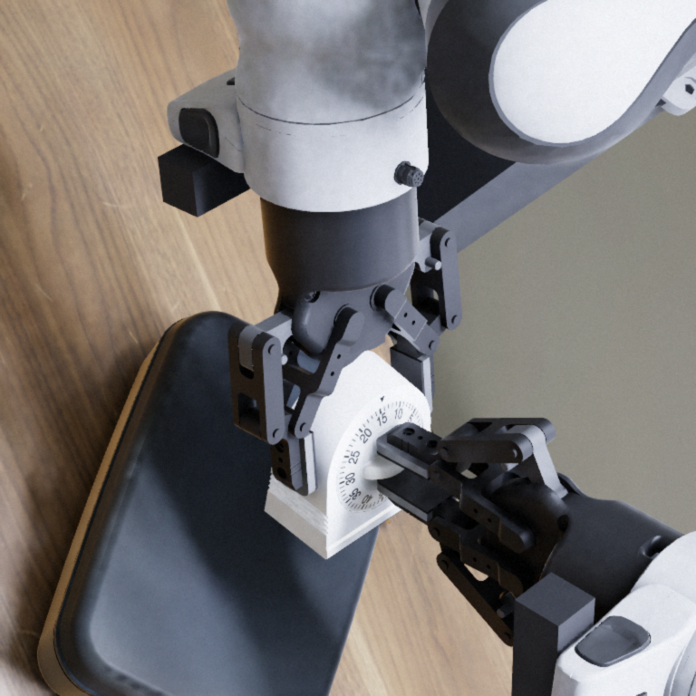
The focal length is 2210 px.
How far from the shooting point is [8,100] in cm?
131.7

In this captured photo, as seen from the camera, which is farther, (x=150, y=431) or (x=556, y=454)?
(x=556, y=454)

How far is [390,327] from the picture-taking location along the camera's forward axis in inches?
43.58

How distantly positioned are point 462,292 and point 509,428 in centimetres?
149.1

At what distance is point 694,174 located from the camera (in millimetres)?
2779

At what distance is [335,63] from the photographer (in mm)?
977

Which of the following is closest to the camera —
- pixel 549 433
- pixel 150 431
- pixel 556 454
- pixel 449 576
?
pixel 549 433

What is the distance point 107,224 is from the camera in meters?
1.322

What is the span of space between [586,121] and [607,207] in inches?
70.90

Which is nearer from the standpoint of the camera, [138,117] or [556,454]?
[138,117]

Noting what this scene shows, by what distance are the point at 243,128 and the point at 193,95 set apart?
56 millimetres

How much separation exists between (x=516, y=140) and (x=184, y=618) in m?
0.384

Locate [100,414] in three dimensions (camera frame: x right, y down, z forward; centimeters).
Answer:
(-14.3, 3.9, 127.8)

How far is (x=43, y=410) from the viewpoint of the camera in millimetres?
1261

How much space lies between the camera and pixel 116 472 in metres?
1.203

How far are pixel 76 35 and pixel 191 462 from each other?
0.304 metres

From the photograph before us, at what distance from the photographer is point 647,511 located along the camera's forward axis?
2.566 meters

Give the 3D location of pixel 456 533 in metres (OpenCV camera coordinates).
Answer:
(0.054, 0.092, 1.094)

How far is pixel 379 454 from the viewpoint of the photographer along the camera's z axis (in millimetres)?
1113

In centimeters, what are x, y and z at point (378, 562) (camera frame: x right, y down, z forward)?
(1.8, 13.0, 133.6)

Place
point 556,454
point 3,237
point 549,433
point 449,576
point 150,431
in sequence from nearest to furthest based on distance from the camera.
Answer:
point 549,433 < point 449,576 < point 150,431 < point 3,237 < point 556,454

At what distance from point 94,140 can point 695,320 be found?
148.2cm

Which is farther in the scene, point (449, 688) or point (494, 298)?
point (494, 298)
